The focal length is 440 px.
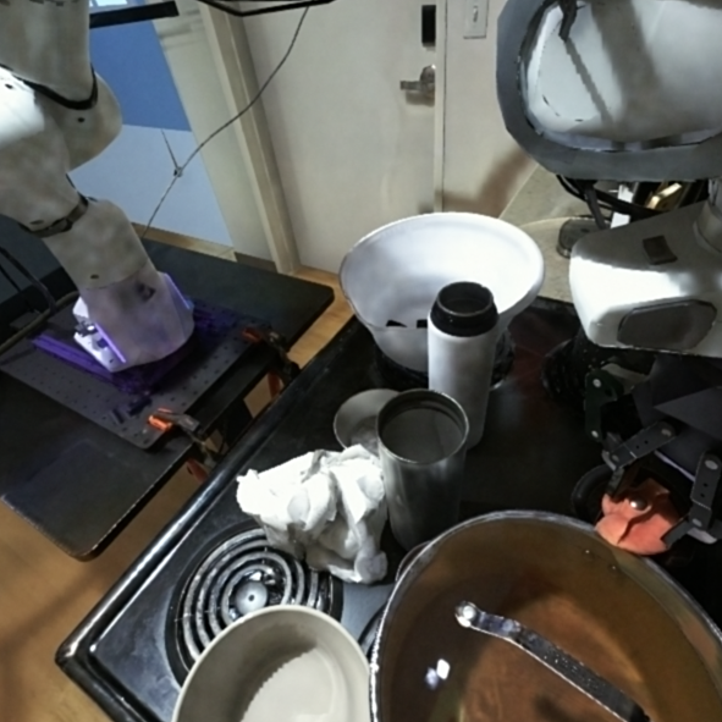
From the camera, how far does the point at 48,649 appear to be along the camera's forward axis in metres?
1.277

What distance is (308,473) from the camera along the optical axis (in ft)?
1.646

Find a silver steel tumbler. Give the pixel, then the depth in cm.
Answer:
(422, 425), 42.4 cm

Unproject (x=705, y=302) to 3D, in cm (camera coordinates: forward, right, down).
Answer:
(16.3, 12.9, -2.2)

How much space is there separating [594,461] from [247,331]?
58.8cm

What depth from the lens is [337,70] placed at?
174.6 cm

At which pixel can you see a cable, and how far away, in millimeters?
[12, 341], 810 millimeters

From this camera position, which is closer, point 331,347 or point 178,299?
point 331,347

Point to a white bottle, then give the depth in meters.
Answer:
(472, 328), 0.417 meters

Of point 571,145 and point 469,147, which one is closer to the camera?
point 571,145

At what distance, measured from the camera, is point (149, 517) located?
154.8 centimetres

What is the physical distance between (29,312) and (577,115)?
1.034m

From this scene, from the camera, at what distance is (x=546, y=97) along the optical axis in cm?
16.3

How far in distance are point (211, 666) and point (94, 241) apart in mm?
532

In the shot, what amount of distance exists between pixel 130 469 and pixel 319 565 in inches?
13.81

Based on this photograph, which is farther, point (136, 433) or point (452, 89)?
point (452, 89)

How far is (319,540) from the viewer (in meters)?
0.445

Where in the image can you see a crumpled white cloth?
[299, 521]

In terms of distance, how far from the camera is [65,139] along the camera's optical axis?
1.757 feet

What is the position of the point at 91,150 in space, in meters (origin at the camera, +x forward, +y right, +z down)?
(0.579, -0.349, -0.271)

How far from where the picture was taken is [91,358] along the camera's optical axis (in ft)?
2.512
